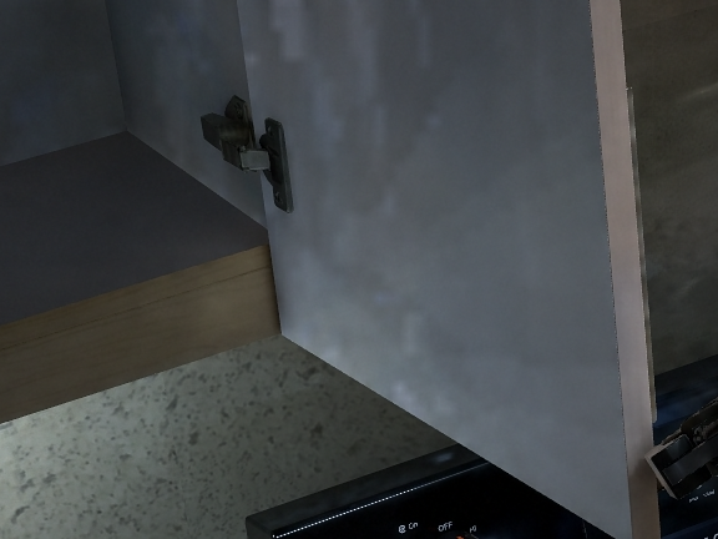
What's the z-distance of the spot at pixel (334, 0) from the camera? Answer in a sentence. Answer: The range from the camera to the spot at pixel (334, 0) is 154 cm.
Need depth of the spot at pixel (504, 131) from the camera. Answer in a sentence. Answer: In this image, the depth of the spot at pixel (504, 131) is roughly 141 cm.
In this picture, how far from the camera is the spot at pixel (600, 493)? Answer in a sentence. Answer: The distance from the camera to the spot at pixel (600, 493) is 143 cm.
distance from camera to the spot at pixel (439, 386)? Answer in a sentence. Answer: From the look of it, the spot at pixel (439, 386) is 157 cm from the camera.
What distance separates the spot at pixel (273, 488) from the camera? Answer in a sentence. Answer: The photo places the spot at pixel (273, 488) at a depth of 212 cm.
the depth at the spot at pixel (292, 302)? Answer in a sentence. Answer: In this image, the depth of the spot at pixel (292, 302) is roughly 172 cm.
Not the pixel distance, the real one: how far is the spot at pixel (600, 493) from the spot at pixel (439, 386)? Answer in a sentence. Answer: The actual distance between the spot at pixel (600, 493) and the spot at pixel (439, 386) is close to 17 cm.
